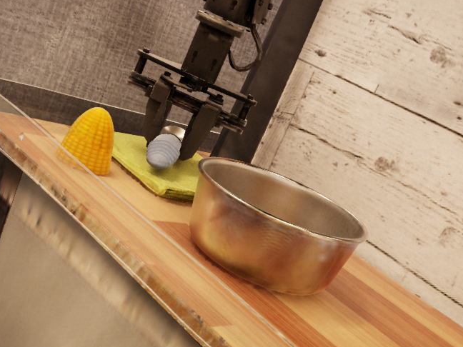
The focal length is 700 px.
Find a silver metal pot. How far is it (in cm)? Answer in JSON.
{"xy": [303, 229], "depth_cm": 39.0}
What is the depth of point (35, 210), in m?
0.490
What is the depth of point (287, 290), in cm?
41.5
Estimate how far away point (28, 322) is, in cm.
48.2
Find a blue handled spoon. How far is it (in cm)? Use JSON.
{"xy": [168, 138], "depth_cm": 53.3}
